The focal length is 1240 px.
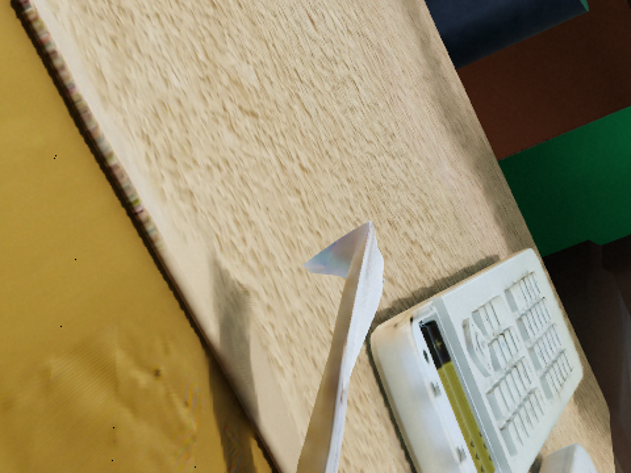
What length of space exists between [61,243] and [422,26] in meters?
0.372

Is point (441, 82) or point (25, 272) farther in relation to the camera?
point (441, 82)

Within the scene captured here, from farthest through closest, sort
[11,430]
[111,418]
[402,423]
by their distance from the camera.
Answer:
[402,423] → [111,418] → [11,430]

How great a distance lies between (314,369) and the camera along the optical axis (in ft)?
0.887

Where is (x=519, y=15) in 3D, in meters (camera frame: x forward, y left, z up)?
(0.643, -0.106, 0.115)

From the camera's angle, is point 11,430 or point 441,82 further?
point 441,82

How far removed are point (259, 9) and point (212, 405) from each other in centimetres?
14.1

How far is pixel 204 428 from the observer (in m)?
0.221

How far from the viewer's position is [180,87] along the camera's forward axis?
262 mm

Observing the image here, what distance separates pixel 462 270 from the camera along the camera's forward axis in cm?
43.8

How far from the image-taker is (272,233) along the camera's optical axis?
10.98 inches

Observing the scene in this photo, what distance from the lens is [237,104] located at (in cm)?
29.0

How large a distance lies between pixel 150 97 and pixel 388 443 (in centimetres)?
10.5

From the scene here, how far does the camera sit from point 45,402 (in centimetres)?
17.9

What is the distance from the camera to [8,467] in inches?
6.52

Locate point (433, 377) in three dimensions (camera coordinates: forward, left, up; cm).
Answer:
(30.3, -2.9, -3.5)

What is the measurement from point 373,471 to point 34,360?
11.8 centimetres
